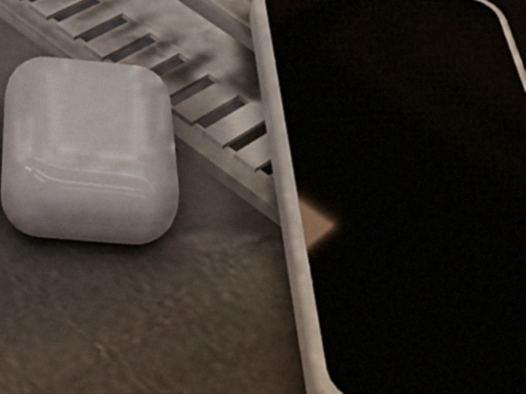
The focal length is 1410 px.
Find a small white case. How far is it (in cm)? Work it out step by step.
Position in the image: (106, 115)
Endpoints: (3, 145), (175, 155)
Size in pixels = sqrt((175 - 3)^2 + (155 - 145)^2) = 172 px
Real size: about 4.1 cm
Depth = focal length * real size / size in pixels = 1410 * 4.1 / 172 = 33.6 cm
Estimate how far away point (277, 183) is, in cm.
34.7
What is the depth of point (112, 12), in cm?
39.8
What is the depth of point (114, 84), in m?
0.347
